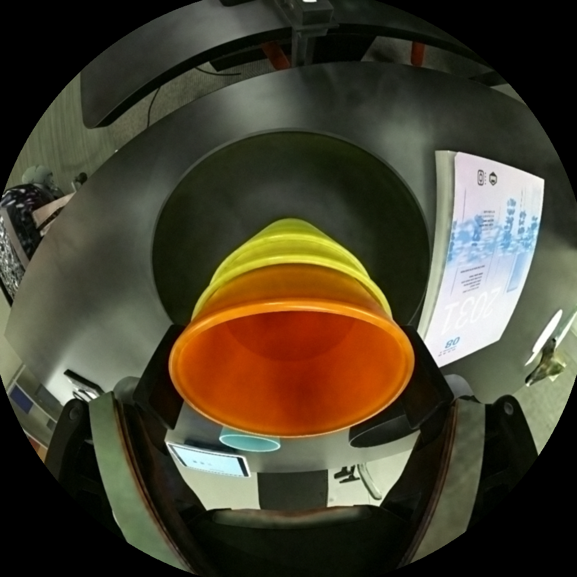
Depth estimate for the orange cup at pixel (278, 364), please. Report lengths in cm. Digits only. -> 10.7
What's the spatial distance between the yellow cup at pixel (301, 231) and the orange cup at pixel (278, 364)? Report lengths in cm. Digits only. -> 7.0
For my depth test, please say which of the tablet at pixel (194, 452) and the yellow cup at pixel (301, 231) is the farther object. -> tablet
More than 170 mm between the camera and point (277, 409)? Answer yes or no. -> No
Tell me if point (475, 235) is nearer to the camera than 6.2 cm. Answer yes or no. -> No
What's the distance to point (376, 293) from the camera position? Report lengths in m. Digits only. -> 0.061
